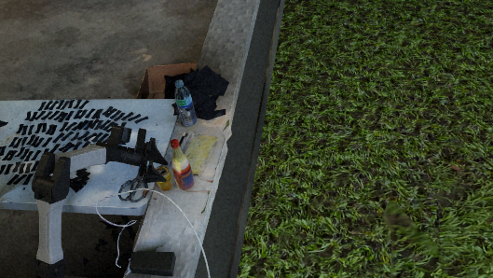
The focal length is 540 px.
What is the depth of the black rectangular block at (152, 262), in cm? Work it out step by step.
Actual span ≈ 14.1 cm
Edges: (130, 261), (174, 264)
Span in pixels = √((174 − 130)² + (264 − 261)²) = 44 px
Depth = focal length × actual span ÷ span in pixels = 540 × 14.1 ÷ 44 = 173.0 cm
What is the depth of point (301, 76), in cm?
352.2
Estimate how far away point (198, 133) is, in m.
2.134
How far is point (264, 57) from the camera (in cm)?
332.9
